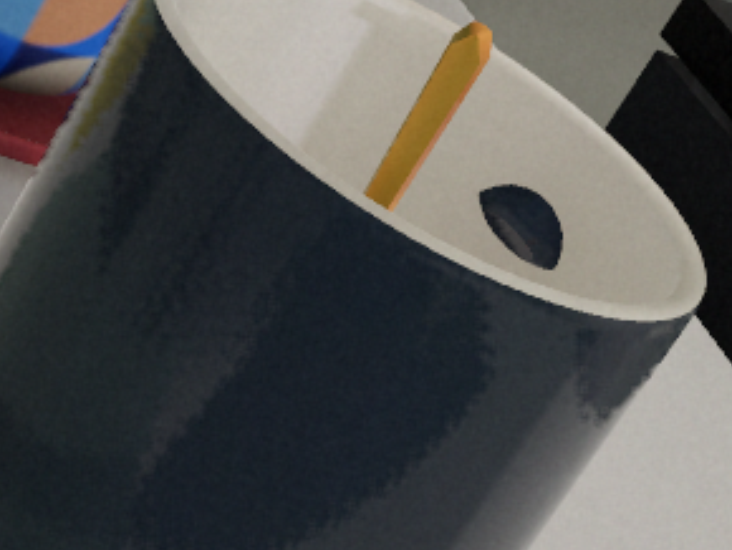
how about the gold spoon at (402, 155), is it farther than 0.5 metres from the camera Nope.
how about pixel (564, 286), is it farther than 0.6 metres from the camera Nope.
how about pixel (495, 87), is it farther than 0.5 metres from the camera Nope.
